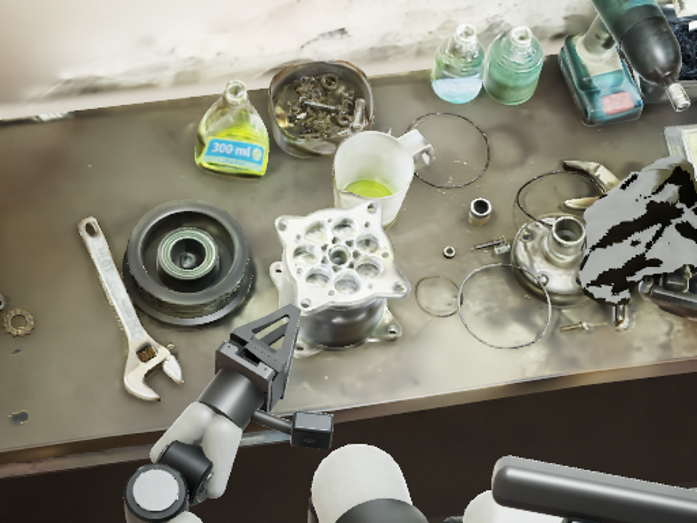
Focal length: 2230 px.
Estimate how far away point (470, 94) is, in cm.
260.7
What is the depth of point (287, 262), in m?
2.372
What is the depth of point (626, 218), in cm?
246.5
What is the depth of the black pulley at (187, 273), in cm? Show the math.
True size ≈ 14.6 cm
Opposite edges: (187, 198), (187, 328)
Size in the image = 328 - 198 = 130 px
Distance from the camera = focal length × true size / size in the image = 2230 × 14.6 / 130 = 250.4 cm
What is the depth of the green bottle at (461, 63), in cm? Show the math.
True size ≈ 5.9 cm
Opposite edges: (434, 58), (484, 68)
Size in the image = √((484 - 434)² + (68 - 58)²) = 51 px
Distance from the camera = focal length × true size / size in the image = 2230 × 5.9 / 51 = 258.0 cm
